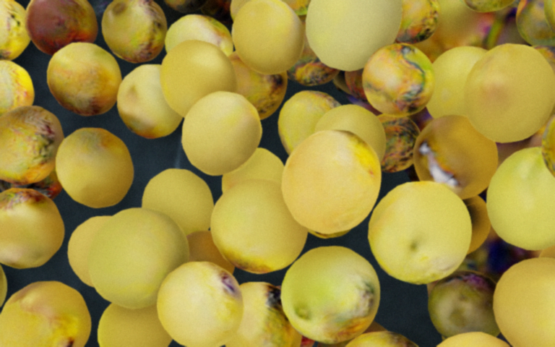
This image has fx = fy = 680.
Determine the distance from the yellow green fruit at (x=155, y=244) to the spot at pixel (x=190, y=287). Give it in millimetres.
22mm
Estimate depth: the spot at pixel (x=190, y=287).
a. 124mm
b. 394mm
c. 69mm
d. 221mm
d
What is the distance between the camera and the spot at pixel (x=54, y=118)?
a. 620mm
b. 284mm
b
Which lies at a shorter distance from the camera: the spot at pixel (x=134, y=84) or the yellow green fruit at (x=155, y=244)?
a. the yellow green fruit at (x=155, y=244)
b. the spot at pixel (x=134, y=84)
a
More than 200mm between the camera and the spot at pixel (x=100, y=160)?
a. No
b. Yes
b
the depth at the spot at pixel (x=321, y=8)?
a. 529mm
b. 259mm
b
